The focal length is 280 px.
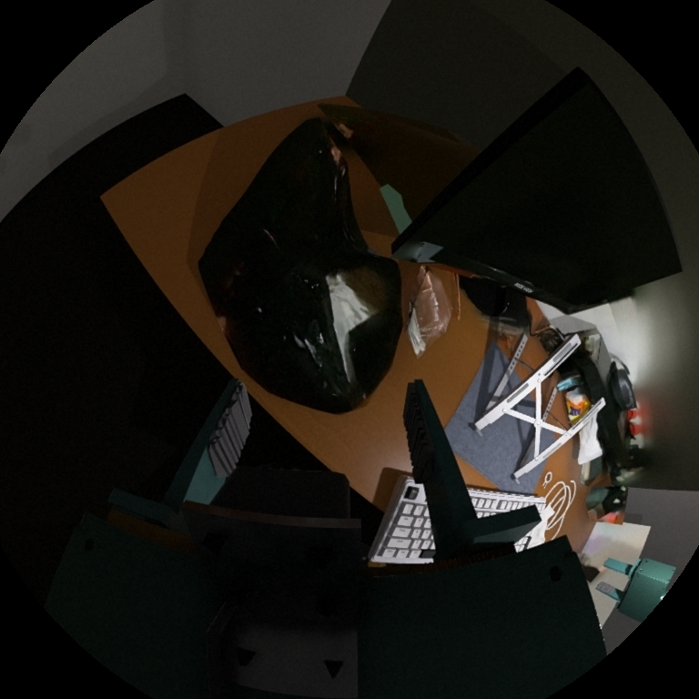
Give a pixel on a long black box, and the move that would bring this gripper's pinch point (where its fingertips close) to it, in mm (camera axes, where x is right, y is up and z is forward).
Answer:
[596,383], offset (571, -52, 309)

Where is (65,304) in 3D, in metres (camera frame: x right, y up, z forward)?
(-1.315, 0.208, 0.776)

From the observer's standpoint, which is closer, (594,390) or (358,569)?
(358,569)

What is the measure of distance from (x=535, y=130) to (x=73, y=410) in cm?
152.6

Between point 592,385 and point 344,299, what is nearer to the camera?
point 344,299

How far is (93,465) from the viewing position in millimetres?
734

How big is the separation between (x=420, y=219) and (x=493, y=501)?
1.518 ft

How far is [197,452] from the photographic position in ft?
0.291

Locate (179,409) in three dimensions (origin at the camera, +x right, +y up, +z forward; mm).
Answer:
(-664, -233, 922)

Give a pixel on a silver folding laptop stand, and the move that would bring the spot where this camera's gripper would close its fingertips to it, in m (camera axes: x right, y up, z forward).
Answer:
(534, 378), offset (0.327, -0.024, 0.259)

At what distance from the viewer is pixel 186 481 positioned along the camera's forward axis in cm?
7.7

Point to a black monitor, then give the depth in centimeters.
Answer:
(531, 227), 25.9 centimeters

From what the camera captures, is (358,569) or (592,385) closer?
(358,569)

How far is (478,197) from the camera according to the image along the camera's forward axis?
0.230 meters

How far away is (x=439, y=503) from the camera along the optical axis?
0.083 m

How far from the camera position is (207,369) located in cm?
98.5

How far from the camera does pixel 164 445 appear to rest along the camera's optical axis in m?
0.874

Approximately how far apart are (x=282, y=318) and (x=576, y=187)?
0.361m

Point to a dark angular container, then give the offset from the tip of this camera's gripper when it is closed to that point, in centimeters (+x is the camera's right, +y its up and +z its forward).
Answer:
(598, 507), offset (83.7, -49.8, 40.2)

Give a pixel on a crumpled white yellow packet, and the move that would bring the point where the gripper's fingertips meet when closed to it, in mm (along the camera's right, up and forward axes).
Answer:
(594, 450), offset (637, -231, 336)

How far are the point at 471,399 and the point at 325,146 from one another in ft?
1.531

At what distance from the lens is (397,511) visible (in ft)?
1.122

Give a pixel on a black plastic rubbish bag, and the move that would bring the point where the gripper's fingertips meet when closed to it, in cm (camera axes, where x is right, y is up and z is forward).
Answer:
(297, 343), offset (-4.9, 3.2, 18.3)
